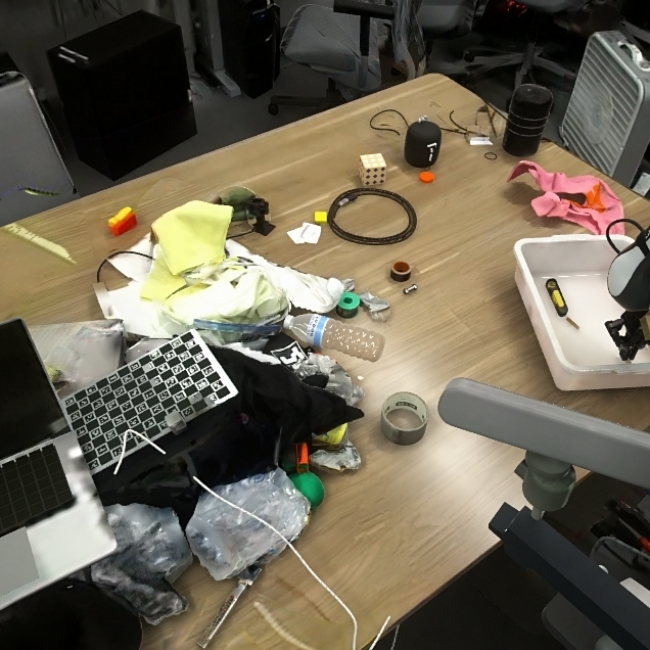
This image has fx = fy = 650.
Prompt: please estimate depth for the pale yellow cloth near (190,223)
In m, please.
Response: 1.35 m

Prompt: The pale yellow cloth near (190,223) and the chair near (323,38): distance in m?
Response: 1.69 m

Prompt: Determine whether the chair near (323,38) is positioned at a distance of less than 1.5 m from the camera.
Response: No

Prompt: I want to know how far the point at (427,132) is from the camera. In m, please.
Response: 1.65 m

